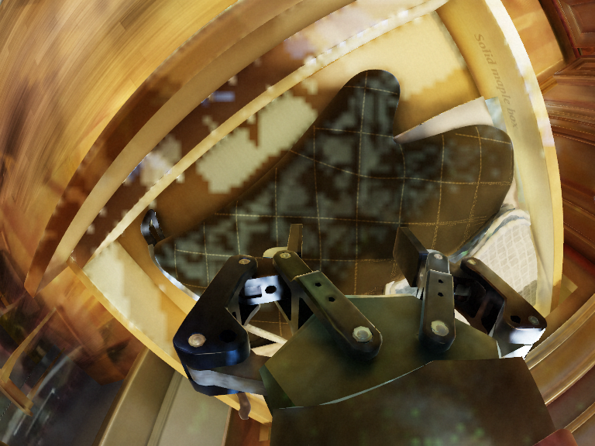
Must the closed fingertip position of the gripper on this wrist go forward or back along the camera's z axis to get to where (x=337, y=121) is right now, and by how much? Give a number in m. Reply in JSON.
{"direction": "forward", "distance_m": 0.022}

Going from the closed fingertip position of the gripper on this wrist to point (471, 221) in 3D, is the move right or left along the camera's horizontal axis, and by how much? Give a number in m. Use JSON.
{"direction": "right", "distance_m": 0.123}

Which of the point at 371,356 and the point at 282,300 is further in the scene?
the point at 282,300

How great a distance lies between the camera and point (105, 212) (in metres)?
0.168

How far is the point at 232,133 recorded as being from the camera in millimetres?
208

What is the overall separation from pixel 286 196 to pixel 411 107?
0.133 m

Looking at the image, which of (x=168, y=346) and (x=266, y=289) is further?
(x=168, y=346)

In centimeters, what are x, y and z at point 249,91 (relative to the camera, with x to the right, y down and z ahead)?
(-2.8, -7.6, 13.6)

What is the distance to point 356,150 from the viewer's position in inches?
7.49

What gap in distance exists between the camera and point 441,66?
0.579ft

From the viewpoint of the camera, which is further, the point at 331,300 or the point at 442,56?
the point at 442,56

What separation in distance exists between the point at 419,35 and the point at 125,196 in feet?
0.891

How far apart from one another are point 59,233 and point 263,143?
0.580 ft

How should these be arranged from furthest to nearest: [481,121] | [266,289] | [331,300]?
1. [481,121]
2. [266,289]
3. [331,300]

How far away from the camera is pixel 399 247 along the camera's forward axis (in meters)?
0.155

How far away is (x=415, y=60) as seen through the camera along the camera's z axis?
177 mm

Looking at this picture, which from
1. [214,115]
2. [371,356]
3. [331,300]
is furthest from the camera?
[214,115]

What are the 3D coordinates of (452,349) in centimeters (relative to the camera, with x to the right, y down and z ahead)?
(4.9, 4.0, 6.6)

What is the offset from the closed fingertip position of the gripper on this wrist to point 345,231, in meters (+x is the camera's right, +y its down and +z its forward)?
(0.004, -0.002, 0.032)

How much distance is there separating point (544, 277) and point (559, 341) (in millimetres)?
95

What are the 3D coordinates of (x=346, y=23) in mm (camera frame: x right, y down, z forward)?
(28, -114, 117)

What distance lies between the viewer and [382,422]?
32mm

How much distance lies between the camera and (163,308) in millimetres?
268

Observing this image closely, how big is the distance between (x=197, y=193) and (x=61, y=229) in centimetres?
12.8

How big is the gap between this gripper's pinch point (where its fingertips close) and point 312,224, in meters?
0.043

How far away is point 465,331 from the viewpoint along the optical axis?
7.4cm

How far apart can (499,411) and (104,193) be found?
207 millimetres
